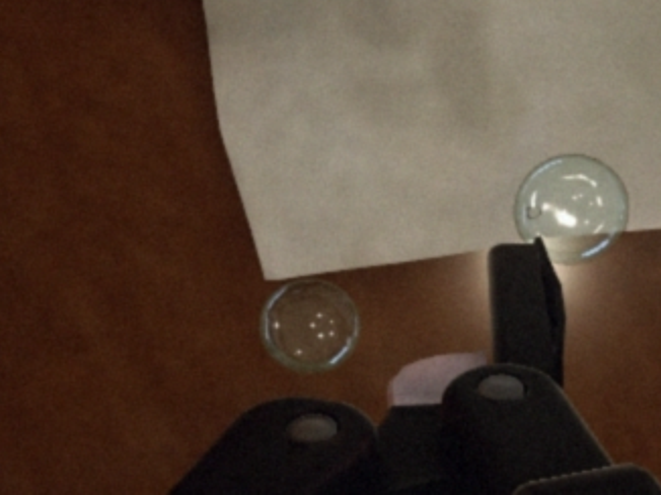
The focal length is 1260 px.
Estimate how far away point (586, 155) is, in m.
0.22
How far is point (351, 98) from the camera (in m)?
0.21
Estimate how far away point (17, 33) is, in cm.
20.9
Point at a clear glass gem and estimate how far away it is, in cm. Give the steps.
Location: (580, 207)
Edge pixels: (533, 170), (612, 249)
Size in pixels = sqrt((612 - 533)^2 + (249 - 170)^2) = 112 px
Real size ≈ 1.9 cm
Depth = focal length * real size / size in pixels = 1260 * 1.9 / 112 = 21.4 cm
